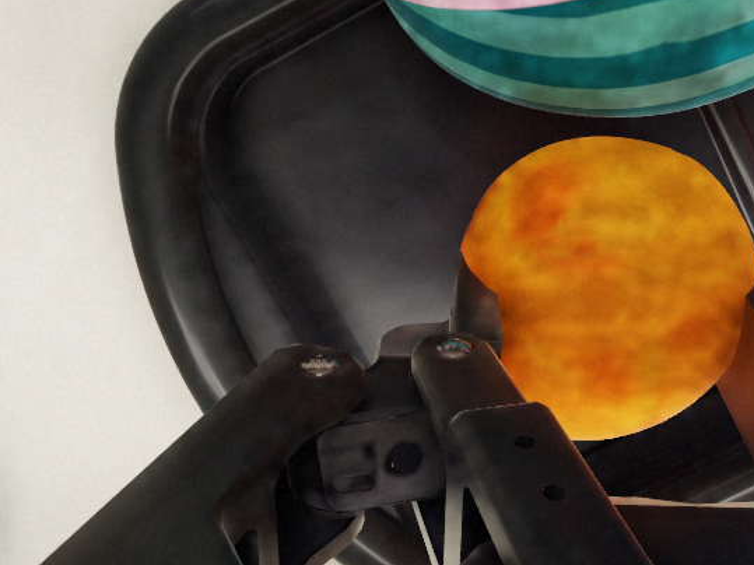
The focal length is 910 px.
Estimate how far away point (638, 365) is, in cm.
14.4
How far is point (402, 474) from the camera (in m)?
0.126
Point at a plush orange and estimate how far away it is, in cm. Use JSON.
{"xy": [610, 308], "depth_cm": 14.2}
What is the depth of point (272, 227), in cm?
20.9
